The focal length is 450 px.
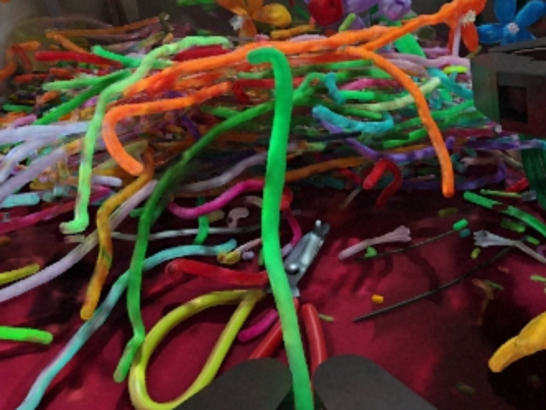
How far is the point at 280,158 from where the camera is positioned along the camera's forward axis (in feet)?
0.525

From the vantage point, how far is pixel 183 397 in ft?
0.751

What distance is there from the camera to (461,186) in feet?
1.103

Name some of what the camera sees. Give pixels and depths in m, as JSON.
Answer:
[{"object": "long turquoise strand", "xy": [48, 371], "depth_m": 0.237}]

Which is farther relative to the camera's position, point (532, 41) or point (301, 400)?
point (532, 41)

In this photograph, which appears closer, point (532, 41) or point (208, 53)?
point (532, 41)

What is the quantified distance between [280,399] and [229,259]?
17.2cm

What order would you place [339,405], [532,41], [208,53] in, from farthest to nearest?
[208,53]
[532,41]
[339,405]

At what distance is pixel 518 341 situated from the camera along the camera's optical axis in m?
0.185

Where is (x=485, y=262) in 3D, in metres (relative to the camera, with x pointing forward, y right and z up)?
(0.289, 0.143, -0.037)

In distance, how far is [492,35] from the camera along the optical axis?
0.453 metres

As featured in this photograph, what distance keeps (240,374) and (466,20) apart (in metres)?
0.428

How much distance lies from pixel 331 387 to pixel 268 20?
0.353 metres

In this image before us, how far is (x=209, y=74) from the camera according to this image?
299mm

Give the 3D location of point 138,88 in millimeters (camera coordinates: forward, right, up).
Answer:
(283, -80, 73)

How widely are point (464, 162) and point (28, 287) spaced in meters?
0.320

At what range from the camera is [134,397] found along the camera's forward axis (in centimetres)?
23.1

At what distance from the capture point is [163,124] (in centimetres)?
32.4
